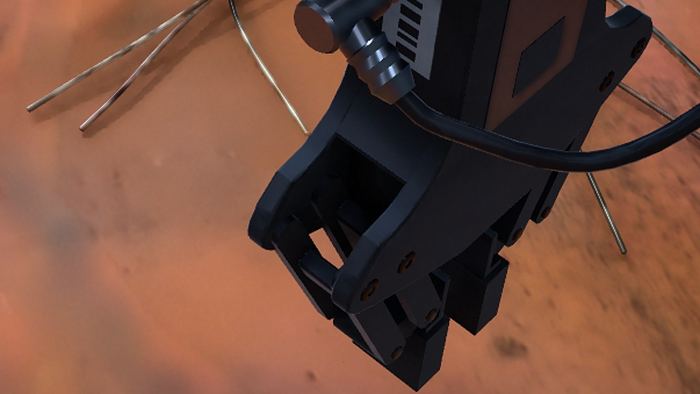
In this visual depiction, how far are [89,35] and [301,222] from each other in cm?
25.2

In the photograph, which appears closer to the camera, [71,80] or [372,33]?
[372,33]

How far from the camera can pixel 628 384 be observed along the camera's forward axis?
1.400 feet

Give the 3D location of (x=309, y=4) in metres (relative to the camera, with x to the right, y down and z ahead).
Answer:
(-0.006, -0.027, 0.216)

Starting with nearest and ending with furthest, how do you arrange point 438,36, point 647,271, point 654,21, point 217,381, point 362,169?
1. point 438,36
2. point 362,169
3. point 217,381
4. point 647,271
5. point 654,21

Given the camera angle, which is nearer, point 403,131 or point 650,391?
point 403,131

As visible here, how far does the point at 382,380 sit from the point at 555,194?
0.368 feet

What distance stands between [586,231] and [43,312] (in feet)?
0.52

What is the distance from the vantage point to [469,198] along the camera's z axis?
0.28 metres

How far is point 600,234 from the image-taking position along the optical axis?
18.25 inches

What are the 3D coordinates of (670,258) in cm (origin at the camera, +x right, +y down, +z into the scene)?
(9.4, 1.8, 45.9)

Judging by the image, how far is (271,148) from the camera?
477 mm

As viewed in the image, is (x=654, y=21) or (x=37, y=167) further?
(x=654, y=21)

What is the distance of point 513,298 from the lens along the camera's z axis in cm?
44.4

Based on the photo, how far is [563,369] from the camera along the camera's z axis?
0.43 m

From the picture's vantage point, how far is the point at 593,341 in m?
0.44

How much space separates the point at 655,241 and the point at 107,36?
0.609ft

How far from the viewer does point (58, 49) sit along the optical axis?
0.50 metres

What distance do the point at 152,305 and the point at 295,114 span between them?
85 millimetres

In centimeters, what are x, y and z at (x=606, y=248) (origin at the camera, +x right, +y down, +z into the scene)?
(7.5, 1.5, 46.0)

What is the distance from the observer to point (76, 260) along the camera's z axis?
0.44 m

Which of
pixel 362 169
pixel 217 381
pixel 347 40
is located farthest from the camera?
pixel 217 381

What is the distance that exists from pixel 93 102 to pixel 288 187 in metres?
0.23
